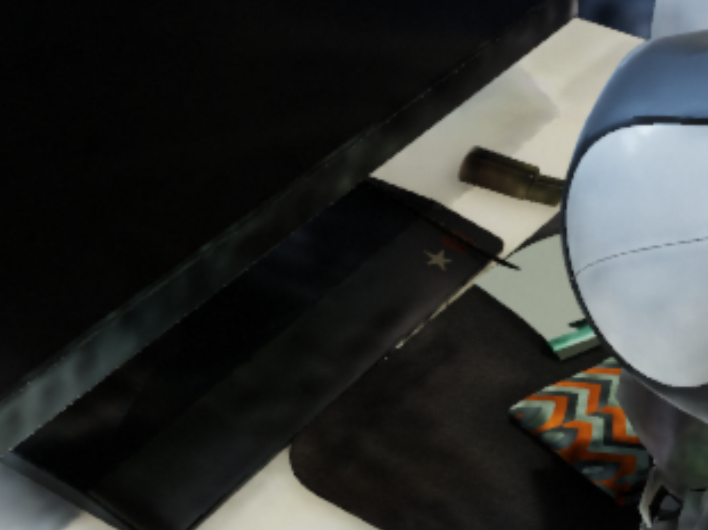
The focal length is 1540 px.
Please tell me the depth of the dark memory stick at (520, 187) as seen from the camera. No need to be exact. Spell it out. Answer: ninety-three centimetres
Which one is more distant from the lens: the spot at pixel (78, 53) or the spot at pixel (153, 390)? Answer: the spot at pixel (153, 390)
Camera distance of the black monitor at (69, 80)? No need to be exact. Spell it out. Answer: sixty centimetres
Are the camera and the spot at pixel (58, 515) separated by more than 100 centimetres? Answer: nope
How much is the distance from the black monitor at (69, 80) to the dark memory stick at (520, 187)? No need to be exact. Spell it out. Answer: thirty-nine centimetres
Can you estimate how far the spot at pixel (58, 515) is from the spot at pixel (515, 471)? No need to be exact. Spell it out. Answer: twenty-one centimetres
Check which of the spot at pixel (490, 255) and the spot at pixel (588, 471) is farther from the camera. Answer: the spot at pixel (490, 255)
